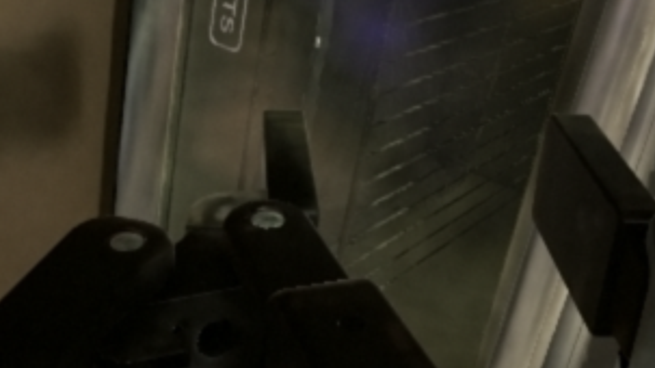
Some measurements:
Question: Quick one: lateral offset from the jaws to the spot at (x=111, y=178)? Reply in plain English.
Answer: 11.2 cm to the left to line up with the spot at (x=111, y=178).

Question: Tell me how much farther the gripper must advance to line up with the spot at (x=111, y=178). Tell me briefly.
Answer: About 33.1 cm along the axis.

